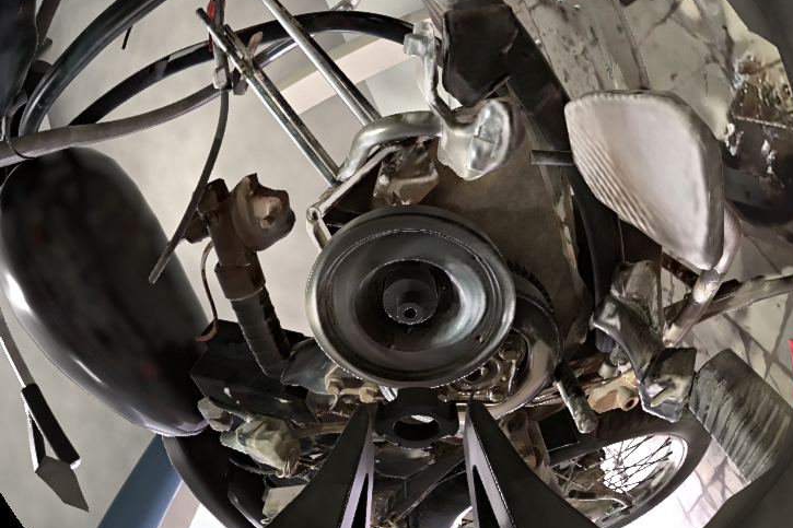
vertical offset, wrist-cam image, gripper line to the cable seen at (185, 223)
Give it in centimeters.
0.6 cm up
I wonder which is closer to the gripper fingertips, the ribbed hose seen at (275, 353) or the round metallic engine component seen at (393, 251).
the round metallic engine component
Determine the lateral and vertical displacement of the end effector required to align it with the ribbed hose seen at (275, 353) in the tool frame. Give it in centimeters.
13.6 cm left, 13.4 cm down
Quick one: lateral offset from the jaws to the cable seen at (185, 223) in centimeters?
18.4 cm left
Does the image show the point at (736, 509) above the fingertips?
nope
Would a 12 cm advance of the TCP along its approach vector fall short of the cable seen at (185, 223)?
yep
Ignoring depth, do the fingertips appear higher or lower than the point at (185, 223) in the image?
lower
